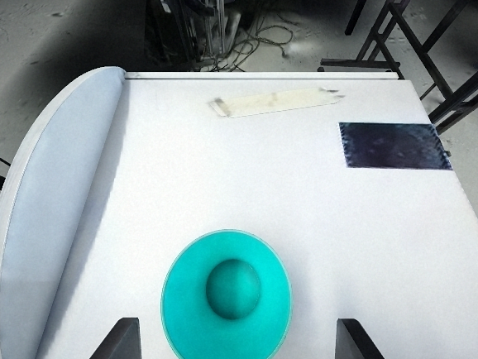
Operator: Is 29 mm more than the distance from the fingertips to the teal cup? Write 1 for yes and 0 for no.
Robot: 0
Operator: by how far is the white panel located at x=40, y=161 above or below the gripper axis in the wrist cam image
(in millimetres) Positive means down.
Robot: -65
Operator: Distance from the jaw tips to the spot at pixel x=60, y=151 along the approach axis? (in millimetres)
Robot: 63
